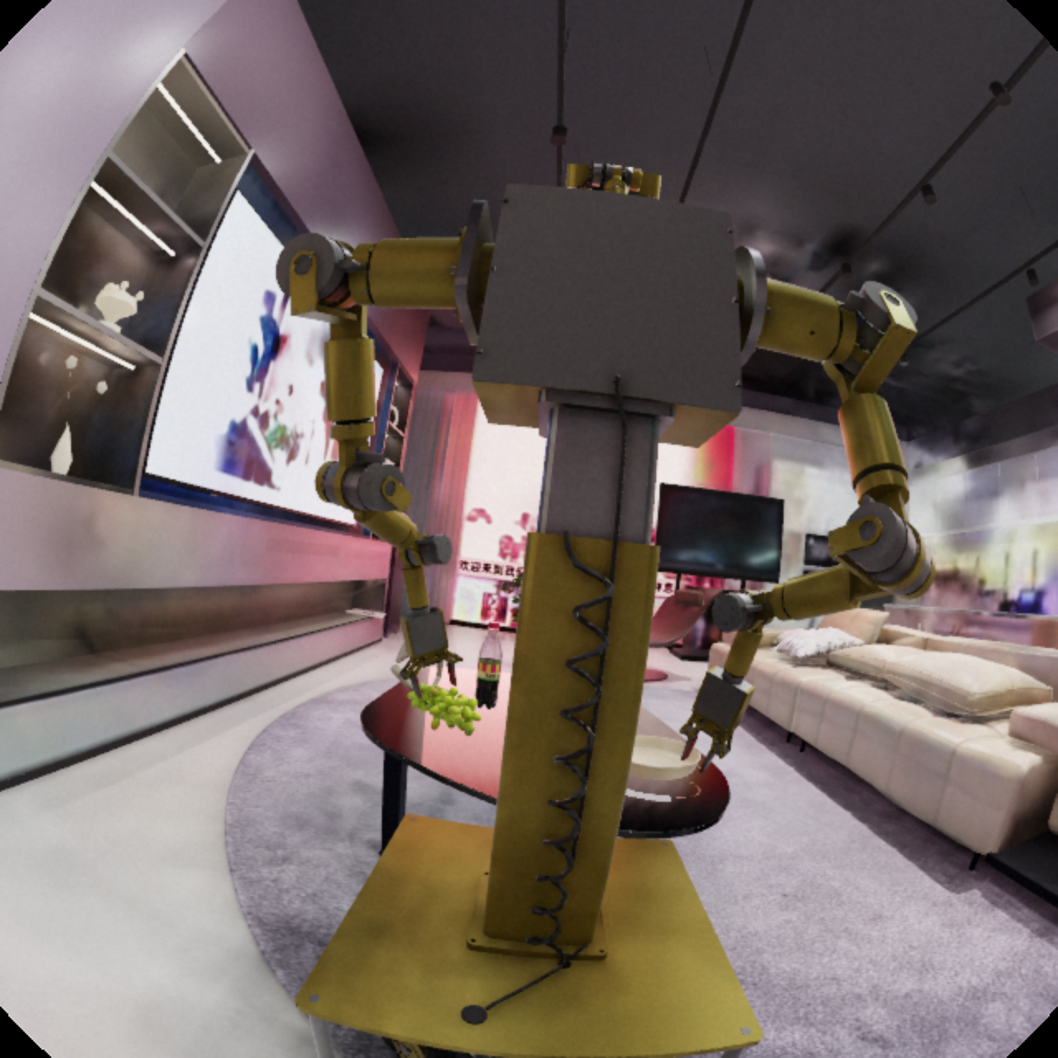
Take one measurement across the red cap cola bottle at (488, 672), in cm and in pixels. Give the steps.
Physical size ≈ 20.6 cm
Edge pixels: (485, 705), (493, 629)
Size in the image = √((493 - 485)² + (705 - 629)²) = 76 px
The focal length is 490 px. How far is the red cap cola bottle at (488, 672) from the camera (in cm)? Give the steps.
Depth = focal length × physical size / size in the image = 490 × 20.6 / 76 = 132.8 cm
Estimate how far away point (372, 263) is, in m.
0.558
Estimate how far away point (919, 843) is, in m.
0.968
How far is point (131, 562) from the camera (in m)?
1.208
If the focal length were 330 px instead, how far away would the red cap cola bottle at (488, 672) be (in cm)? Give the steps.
Depth = focal length × physical size / size in the image = 330 × 20.6 / 76 = 89.4 cm
